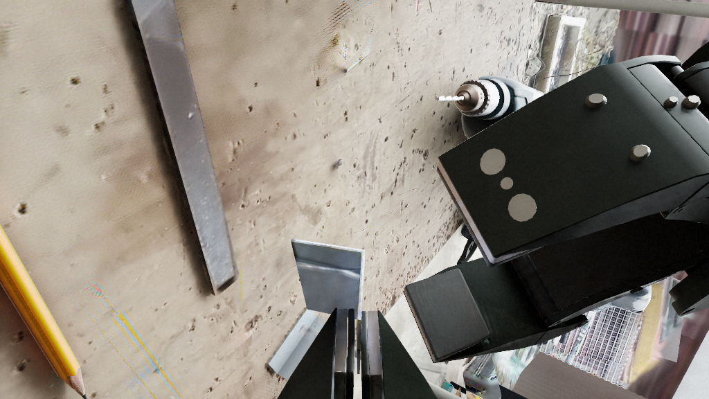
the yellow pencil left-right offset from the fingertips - 11 cm left
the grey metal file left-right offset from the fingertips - 7 cm left
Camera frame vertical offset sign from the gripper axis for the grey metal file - up
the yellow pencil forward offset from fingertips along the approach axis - 3 cm
